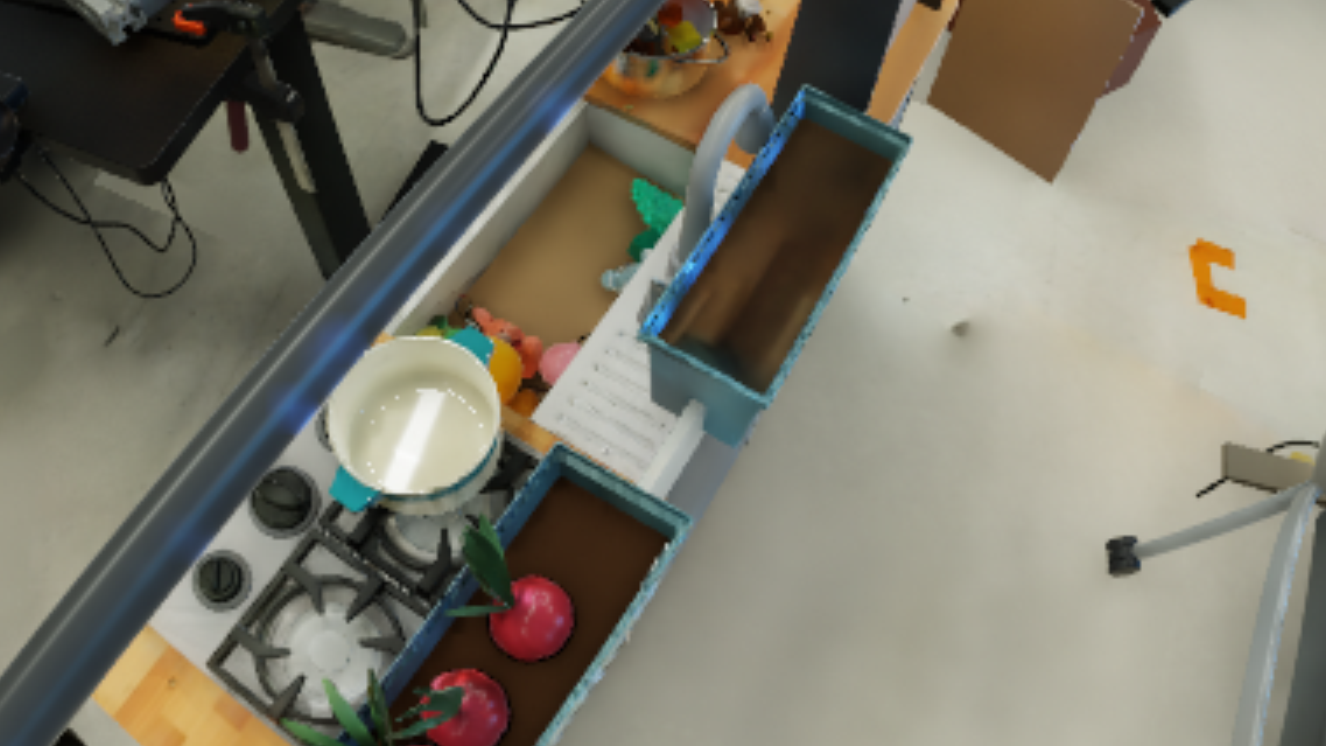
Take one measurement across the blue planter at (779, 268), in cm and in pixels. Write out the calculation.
True size ≈ 10.2 cm
Edges: (709, 227), (830, 297)
Apparent size = √((830 - 709)² + (297 - 227)²) = 140 px
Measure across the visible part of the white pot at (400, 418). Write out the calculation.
True size ≈ 13.2 cm
Edges: (409, 336), (418, 514)
Apparent size = √((418 - 409)² + (514 - 336)²) = 178 px
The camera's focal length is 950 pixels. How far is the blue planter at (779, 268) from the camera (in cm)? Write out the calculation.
Distance = focal length × true size / apparent size = 950 × 10.2 / 140 = 69.2 cm
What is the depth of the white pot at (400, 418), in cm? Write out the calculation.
Distance = focal length × true size / apparent size = 950 × 13.2 / 178 = 70.4 cm
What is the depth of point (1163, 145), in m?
1.648
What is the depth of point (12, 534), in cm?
127.6
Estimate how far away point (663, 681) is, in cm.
116.4
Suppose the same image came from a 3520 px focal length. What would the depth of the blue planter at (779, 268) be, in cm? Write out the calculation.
Distance = focal length × true size / apparent size = 3520 × 10.2 / 140 = 256.5 cm
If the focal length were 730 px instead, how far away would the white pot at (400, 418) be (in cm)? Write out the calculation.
Distance = focal length × true size / apparent size = 730 × 13.2 / 178 = 54.1 cm
